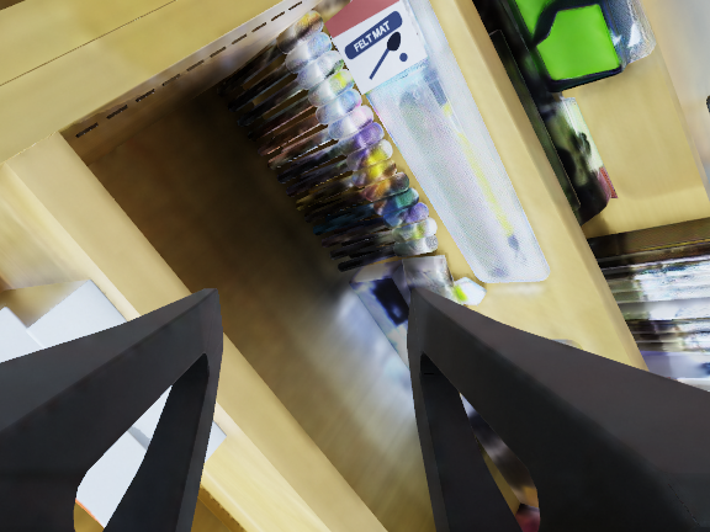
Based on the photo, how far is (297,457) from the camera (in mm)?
278

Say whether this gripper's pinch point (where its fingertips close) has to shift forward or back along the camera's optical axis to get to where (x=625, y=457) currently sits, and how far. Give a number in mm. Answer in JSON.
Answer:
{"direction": "back", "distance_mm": 72}

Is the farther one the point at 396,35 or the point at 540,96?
the point at 540,96

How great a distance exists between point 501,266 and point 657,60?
389mm

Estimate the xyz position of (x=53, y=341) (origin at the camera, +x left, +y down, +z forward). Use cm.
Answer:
(13.3, 3.3, 22.2)

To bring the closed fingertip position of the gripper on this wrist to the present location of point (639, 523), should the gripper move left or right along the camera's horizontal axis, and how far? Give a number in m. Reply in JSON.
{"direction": "right", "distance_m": 0.028}

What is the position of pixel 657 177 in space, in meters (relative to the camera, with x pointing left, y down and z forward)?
(-0.448, -0.131, 0.807)

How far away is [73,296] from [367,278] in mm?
462

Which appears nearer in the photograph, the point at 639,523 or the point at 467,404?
the point at 639,523

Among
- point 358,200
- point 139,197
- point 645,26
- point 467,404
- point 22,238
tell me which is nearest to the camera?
point 22,238

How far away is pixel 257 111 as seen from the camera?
0.577 m

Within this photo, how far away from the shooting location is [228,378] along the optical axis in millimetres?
256

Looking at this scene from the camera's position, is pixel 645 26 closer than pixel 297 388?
No

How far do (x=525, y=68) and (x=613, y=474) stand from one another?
82.7 centimetres

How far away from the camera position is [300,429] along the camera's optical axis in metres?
0.281

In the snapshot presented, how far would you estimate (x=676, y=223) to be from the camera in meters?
0.833

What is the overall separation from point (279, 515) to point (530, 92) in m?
0.692

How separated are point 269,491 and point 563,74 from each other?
677mm

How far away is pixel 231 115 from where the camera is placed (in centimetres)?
60.0

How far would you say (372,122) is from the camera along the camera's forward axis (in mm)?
542

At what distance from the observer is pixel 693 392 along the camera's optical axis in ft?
0.162

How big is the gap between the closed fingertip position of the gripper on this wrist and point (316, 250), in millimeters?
555

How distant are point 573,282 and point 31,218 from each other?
0.478 metres

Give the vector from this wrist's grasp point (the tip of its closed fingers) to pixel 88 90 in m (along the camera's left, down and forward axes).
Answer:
(0.109, -0.088, 0.113)

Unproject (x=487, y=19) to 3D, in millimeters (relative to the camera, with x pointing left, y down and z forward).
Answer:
(-187, -351, 756)

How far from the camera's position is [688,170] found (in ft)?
2.551

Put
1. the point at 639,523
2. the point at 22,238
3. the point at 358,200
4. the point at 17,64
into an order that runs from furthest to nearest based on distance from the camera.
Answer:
the point at 358,200
the point at 22,238
the point at 17,64
the point at 639,523
